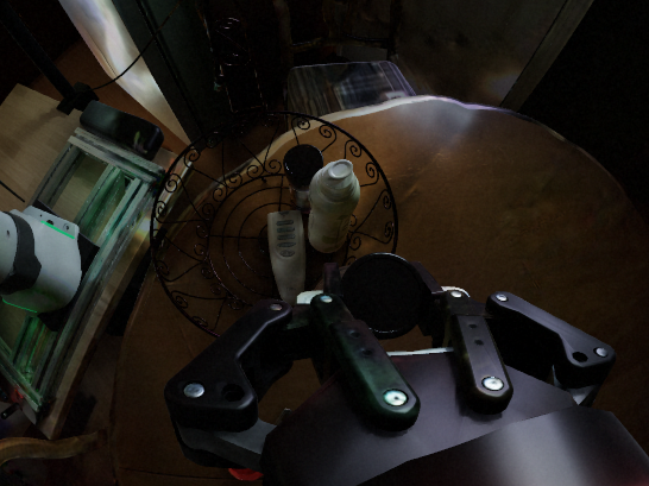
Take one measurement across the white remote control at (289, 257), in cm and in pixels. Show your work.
Real span ≈ 4.6 cm
Edges: (271, 259), (305, 256)
Span in the image = √((305 - 271)² + (259 - 256)²) = 34 px
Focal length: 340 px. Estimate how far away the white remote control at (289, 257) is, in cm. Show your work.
Depth = focal length × real span / span in the image = 340 × 4.6 / 34 = 46.0 cm
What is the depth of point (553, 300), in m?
0.444
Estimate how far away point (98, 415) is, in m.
1.049
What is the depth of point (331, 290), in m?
0.132
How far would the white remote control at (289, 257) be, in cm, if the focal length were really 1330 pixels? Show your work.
Depth = focal length × real span / span in the image = 1330 × 4.6 / 34 = 179.9 cm
